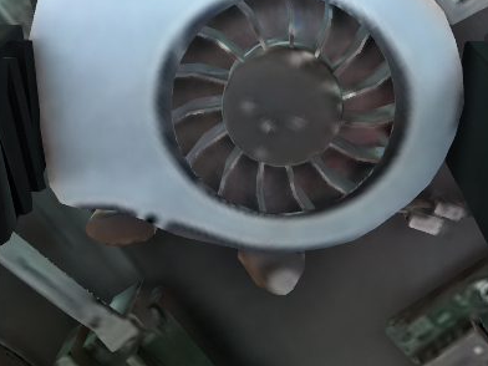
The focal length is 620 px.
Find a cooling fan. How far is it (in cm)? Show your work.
Location: (141, 81)
Edges: (44, 153), (461, 69)
Apparent size = √((461 − 44)² + (153 − 69)²) = 425 px
Real size ≈ 5.8 cm
Depth = focal length × real size ÷ apparent size = 620 × 5.8 ÷ 425 = 8.5 cm
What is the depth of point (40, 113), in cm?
8.4
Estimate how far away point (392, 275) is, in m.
0.12
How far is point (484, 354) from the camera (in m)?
0.12
